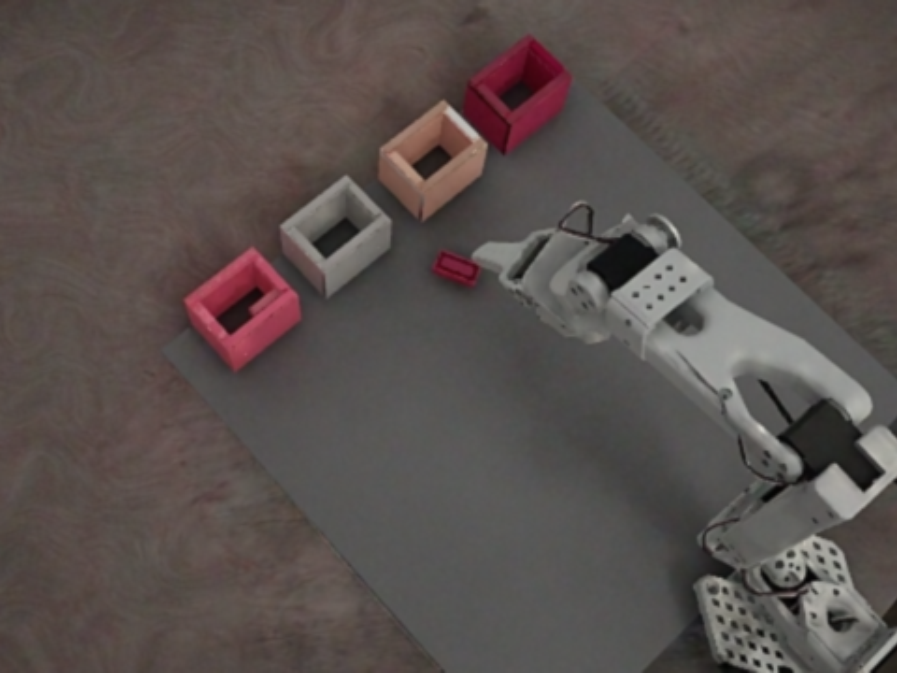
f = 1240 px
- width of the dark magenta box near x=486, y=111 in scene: 3.1in
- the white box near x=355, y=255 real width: 2.9in
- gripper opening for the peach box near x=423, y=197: 3.0in
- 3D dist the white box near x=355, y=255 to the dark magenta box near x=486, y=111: 6.0in
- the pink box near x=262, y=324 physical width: 2.7in
